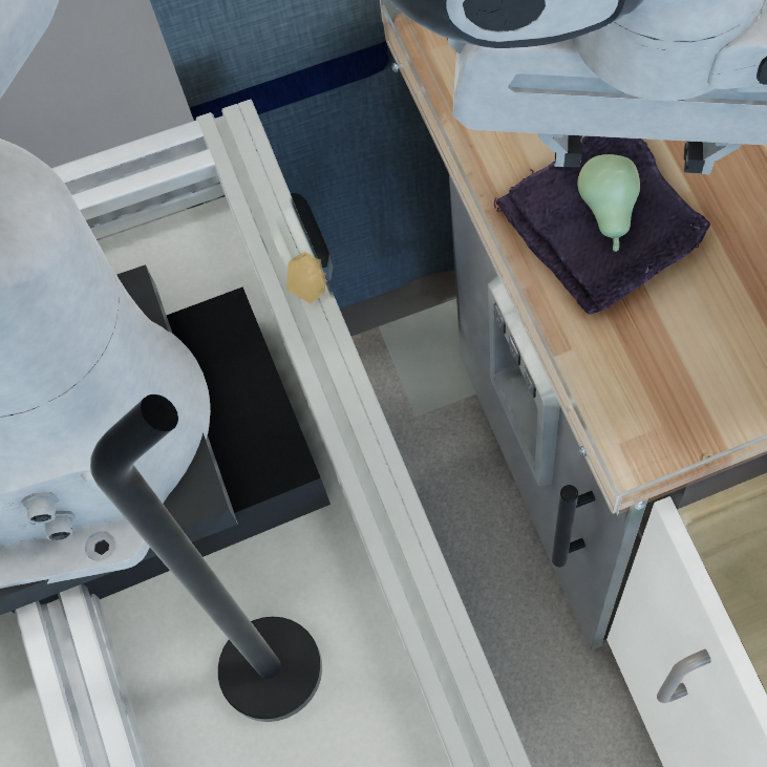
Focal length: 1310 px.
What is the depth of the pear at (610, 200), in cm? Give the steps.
Physical size ≈ 3.3 cm
Edge pixels: (592, 211), (639, 185)
Apparent size = √((639 - 592)² + (211 - 185)²) = 54 px
Depth = focal length · physical size / apparent size = 1310 · 3.3 / 54 = 80.1 cm
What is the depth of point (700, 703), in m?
0.937
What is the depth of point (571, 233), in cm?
83.1
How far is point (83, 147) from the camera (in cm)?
147.2
